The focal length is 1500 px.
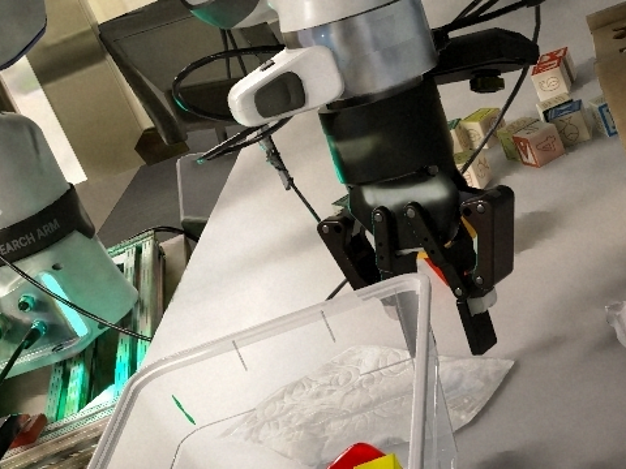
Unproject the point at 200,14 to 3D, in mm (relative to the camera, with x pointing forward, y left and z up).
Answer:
(961, 72, 141)

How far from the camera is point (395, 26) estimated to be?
881 mm

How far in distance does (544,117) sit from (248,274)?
1.011 ft

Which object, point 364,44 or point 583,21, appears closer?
point 364,44

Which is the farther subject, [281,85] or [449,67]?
[449,67]

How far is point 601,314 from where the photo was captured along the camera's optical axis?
101.8 centimetres

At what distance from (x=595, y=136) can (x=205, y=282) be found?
1.271 feet

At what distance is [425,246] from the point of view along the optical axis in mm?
924

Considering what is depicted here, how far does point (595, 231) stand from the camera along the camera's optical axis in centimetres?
115.3

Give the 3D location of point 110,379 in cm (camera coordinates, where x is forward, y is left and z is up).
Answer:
(154.4, 21.0, -15.0)

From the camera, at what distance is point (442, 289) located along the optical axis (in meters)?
1.171

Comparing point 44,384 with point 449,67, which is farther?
point 44,384

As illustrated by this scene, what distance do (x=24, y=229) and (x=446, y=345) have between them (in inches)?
23.00

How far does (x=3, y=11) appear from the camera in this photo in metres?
1.468

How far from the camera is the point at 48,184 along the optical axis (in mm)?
1518

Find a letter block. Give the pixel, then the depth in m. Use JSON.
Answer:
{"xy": [573, 73], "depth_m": 1.524}

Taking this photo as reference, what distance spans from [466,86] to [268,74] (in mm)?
815

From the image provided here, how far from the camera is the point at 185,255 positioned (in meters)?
1.818
